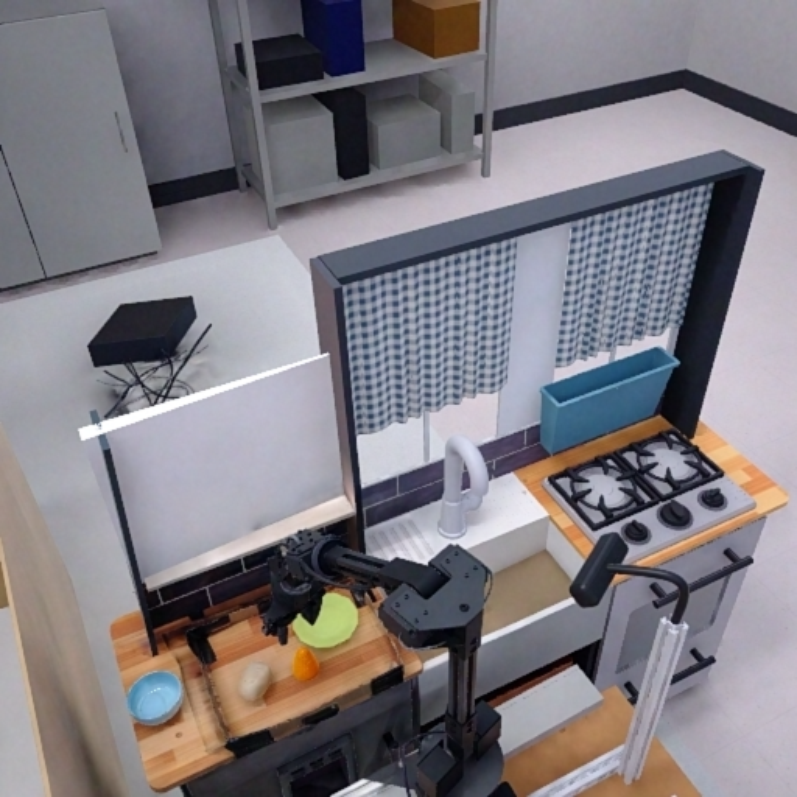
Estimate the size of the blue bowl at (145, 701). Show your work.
Real span ~ 7.7 cm
Edge pixels: (134, 719), (176, 677)
Span in the image = sqrt((176 - 134)**2 + (719 - 677)**2) = 59 px
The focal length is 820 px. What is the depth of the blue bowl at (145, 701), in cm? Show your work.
Distance = focal length * real span / span in the image = 820 * 7.7 / 59 = 107.0 cm
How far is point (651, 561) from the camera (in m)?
1.297
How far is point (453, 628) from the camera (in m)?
0.739
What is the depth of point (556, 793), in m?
1.008
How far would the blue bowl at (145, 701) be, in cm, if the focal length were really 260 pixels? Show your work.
Distance = focal length * real span / span in the image = 260 * 7.7 / 59 = 33.9 cm
